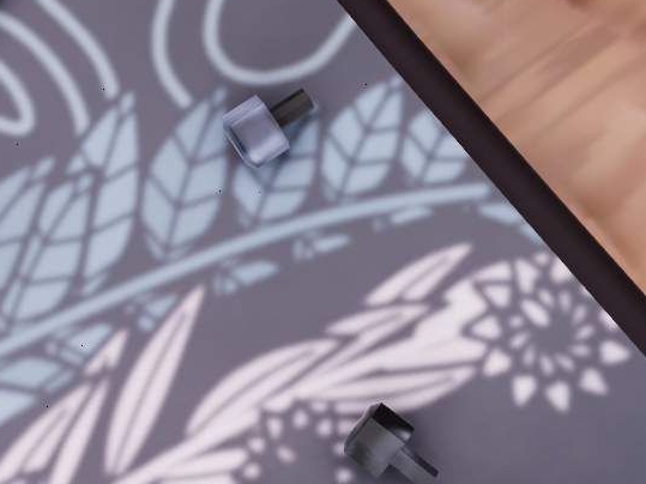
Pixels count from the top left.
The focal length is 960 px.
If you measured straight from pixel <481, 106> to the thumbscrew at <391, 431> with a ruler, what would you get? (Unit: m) 0.059
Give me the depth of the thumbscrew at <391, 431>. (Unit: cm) 14.6
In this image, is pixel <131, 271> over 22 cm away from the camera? Nope.
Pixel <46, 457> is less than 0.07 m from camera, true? Nope.
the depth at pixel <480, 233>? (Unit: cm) 16.1
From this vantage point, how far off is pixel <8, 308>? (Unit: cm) 16.1
